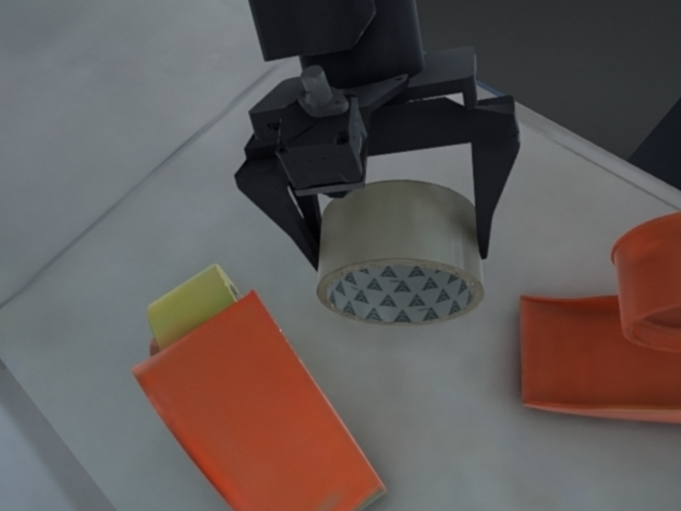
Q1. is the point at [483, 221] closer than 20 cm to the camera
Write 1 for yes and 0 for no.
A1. 0

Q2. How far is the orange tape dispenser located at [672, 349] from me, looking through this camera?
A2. 31.1 cm

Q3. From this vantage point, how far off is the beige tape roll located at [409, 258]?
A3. 27.6 cm

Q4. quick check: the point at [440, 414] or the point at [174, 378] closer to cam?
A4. the point at [174, 378]

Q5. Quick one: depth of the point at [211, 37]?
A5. 56.1 cm

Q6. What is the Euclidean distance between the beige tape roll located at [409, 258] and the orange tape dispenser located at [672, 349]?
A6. 15.1 cm

